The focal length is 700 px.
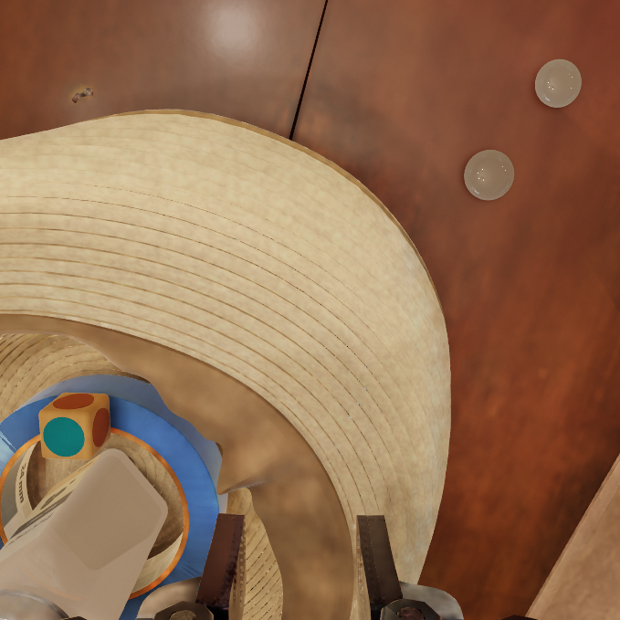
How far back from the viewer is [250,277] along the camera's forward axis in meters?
0.213

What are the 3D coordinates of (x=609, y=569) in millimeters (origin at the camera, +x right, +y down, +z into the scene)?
(147, 127, 341)

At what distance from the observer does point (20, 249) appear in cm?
20.4

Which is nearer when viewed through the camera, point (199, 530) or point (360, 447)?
point (360, 447)

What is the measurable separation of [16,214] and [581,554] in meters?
0.297

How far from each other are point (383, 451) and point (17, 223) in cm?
13.8

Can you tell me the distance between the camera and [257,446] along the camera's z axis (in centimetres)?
23.7

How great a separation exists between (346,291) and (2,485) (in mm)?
176

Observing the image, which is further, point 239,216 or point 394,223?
point 394,223

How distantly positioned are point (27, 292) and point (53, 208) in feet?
0.101

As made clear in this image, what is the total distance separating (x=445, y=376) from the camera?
252mm

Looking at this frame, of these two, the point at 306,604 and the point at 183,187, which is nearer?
the point at 183,187

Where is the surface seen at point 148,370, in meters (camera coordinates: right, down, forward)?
(-0.054, 0.020, 0.234)

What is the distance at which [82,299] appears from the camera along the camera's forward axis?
0.708ft

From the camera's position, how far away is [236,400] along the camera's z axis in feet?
0.762

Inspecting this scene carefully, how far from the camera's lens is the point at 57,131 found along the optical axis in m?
0.210

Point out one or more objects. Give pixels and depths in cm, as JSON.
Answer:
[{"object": "glass pebble", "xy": [549, 89], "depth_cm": 28.5}, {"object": "wooden die", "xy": [75, 433], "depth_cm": 26.2}]

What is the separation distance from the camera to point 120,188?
20.3cm
